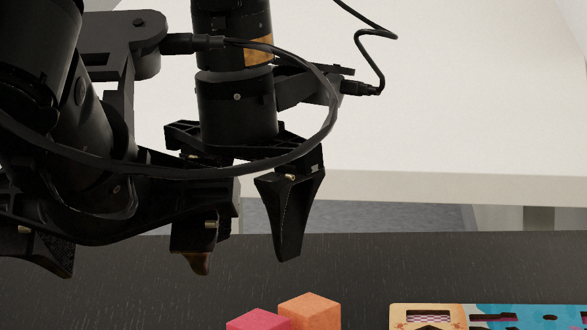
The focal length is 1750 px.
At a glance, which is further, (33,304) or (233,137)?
(33,304)

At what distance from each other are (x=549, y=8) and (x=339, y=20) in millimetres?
273

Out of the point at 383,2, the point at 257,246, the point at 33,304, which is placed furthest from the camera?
the point at 383,2

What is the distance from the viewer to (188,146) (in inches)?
51.68

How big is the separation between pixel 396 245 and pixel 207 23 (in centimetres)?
38.8

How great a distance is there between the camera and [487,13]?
2.211 meters

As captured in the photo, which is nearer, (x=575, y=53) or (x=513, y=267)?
(x=513, y=267)

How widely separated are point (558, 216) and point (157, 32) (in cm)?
141.7

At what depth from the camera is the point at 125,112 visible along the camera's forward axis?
2.932 ft

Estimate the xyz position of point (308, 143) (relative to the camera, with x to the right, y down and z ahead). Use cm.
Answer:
(0.7, -1.0, 79.4)

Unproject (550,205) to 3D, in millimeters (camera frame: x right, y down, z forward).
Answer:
(241, 38, 1636)

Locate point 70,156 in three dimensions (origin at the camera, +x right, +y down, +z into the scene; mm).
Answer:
(-92, -4, 724)

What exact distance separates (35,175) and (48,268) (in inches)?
5.77

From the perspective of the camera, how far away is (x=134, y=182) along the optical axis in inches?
34.82

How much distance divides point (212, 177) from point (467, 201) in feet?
3.021

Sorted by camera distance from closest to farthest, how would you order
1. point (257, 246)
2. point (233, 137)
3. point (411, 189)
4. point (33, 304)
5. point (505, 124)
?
point (233, 137), point (33, 304), point (257, 246), point (411, 189), point (505, 124)

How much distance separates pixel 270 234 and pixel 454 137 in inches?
10.28

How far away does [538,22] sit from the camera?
2162 mm

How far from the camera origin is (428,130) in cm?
175.9

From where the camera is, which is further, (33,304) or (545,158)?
(545,158)

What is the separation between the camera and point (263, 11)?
1232mm

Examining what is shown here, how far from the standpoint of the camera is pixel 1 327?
138.8cm

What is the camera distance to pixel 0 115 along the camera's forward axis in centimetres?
72.4
